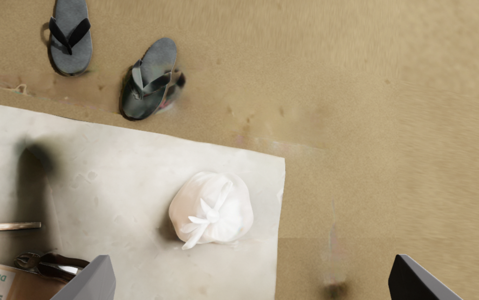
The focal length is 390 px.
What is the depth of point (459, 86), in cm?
135.4
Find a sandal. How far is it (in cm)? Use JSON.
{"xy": [71, 14], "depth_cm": 110.7}
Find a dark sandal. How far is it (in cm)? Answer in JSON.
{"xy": [140, 86], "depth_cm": 105.7}
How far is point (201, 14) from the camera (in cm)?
121.5
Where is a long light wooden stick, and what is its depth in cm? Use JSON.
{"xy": [2, 227], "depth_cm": 79.6}
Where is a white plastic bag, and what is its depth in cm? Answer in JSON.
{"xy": [212, 202], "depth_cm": 80.7}
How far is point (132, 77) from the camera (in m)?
1.10
